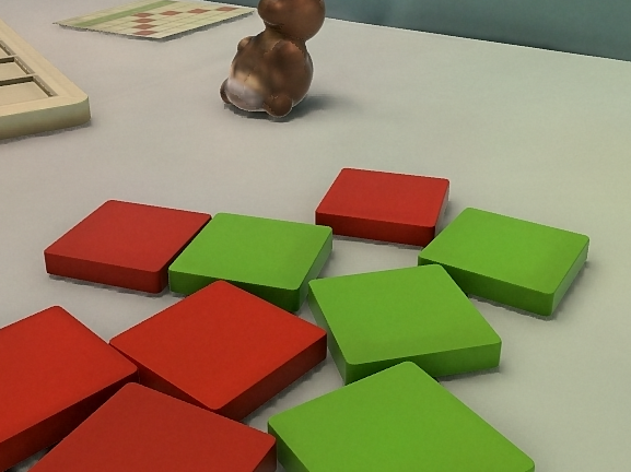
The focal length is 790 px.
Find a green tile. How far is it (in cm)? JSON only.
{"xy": [529, 249], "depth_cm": 15.1}
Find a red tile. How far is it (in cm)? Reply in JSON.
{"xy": [252, 344], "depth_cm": 12.5}
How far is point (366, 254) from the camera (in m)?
0.16
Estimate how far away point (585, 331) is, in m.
0.14
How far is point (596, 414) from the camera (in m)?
0.12
